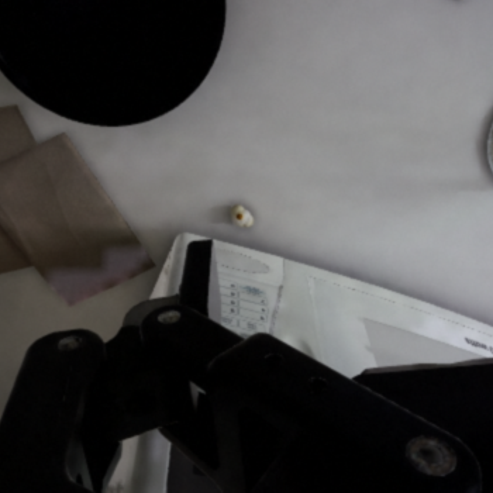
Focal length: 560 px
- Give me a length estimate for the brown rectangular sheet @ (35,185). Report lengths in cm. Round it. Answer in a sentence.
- Along its longest axis, the brown rectangular sheet @ (35,185) measures 16 cm.
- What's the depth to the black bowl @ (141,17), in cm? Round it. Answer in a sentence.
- The estimated depth of the black bowl @ (141,17) from the camera is 45 cm.
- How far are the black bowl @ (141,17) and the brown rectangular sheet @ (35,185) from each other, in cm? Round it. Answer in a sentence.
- distance from the black bowl @ (141,17) to the brown rectangular sheet @ (35,185) is roughly 19 cm
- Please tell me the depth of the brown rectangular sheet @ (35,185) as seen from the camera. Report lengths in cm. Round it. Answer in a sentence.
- The z-distance from the camera to the brown rectangular sheet @ (35,185) is 52 cm.
